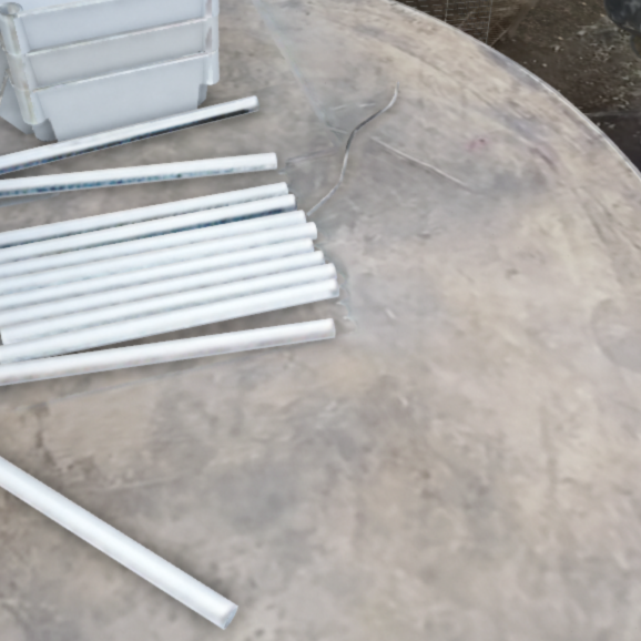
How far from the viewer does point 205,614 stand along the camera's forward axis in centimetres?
41.8

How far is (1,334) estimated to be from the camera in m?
0.518

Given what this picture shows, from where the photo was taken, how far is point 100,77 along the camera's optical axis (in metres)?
0.614

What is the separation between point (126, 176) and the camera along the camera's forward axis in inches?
24.71

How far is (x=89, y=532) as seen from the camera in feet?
1.437

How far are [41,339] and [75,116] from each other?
0.220 m

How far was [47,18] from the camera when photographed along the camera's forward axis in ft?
1.844

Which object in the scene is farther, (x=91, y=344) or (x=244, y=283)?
(x=244, y=283)

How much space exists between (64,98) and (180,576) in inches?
15.64

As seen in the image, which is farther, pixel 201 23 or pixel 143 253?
pixel 201 23

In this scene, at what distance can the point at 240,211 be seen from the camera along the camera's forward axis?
24.05 inches

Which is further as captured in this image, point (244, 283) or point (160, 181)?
point (160, 181)

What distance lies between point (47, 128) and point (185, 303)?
0.749 ft

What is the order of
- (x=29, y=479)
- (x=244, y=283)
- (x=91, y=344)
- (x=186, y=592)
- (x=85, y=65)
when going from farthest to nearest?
(x=85, y=65) > (x=244, y=283) > (x=91, y=344) > (x=29, y=479) > (x=186, y=592)

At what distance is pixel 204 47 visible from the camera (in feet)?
2.111

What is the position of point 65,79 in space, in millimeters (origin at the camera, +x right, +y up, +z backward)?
(-203, 192, -608)

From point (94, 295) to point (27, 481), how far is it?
0.147m

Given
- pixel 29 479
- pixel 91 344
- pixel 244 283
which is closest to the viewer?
pixel 29 479

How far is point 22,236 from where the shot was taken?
57.6cm

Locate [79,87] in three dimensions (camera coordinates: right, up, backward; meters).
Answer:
(-0.195, 0.189, -0.616)

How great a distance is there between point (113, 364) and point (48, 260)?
10.7 centimetres

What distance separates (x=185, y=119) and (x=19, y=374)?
28.8cm

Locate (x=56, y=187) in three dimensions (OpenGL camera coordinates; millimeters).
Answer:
(-214, 107, -617)
